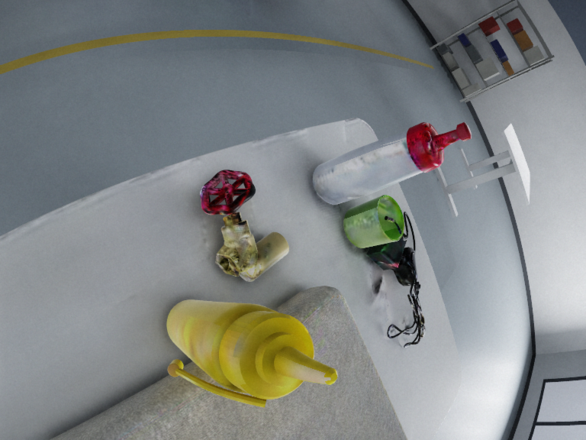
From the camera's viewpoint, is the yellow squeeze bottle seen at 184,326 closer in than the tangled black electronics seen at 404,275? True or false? True.
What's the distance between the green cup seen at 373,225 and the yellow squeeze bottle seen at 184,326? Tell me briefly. About 0.238 m, straight-line.
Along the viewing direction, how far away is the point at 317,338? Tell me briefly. Estimated at 0.237 m.
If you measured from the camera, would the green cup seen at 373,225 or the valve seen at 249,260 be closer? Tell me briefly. Going with the valve.
